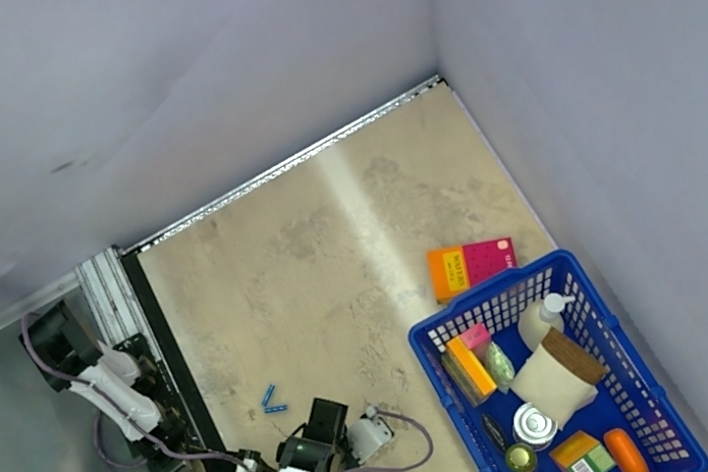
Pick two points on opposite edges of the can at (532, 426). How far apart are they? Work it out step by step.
Physical size: about 6.6 cm
Edge pixels: (514, 417), (552, 437)
Size in the image = sqrt((552 - 514)^2 + (437 - 417)^2) = 43 px
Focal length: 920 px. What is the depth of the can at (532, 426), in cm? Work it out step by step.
Distance = focal length * physical size / size in the image = 920 * 6.6 / 43 = 141.2 cm
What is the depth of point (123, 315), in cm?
181.8
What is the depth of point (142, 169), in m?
1.670
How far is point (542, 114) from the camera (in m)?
1.340
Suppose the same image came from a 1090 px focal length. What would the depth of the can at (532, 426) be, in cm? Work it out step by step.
Distance = focal length * physical size / size in the image = 1090 * 6.6 / 43 = 167.3 cm
